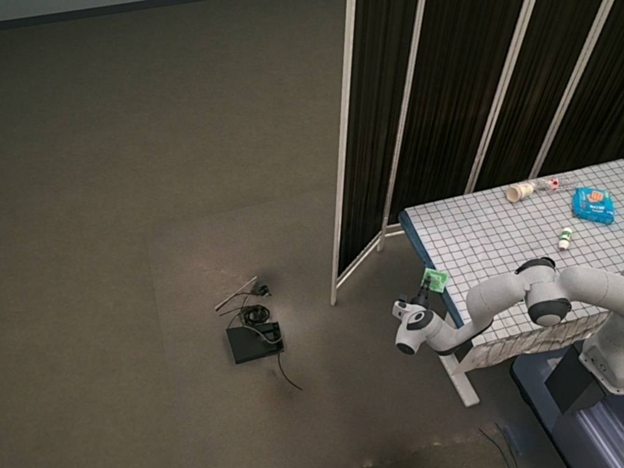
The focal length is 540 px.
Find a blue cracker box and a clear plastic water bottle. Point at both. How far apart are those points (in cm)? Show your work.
Blue cracker box: pixel (588, 199), depth ≈ 234.0 cm
Clear plastic water bottle: pixel (573, 180), depth ≈ 240.7 cm
Difference in the image plane ≈ 9.6 cm
Depth difference = 240.7 - 234.0 = 6.7 cm
Total distance = √(difference in the image plane² + depth difference²) = √(9.6² + 6.7²) = 11.7 cm
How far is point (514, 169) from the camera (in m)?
3.11
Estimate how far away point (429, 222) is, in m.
2.31
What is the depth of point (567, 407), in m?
2.07
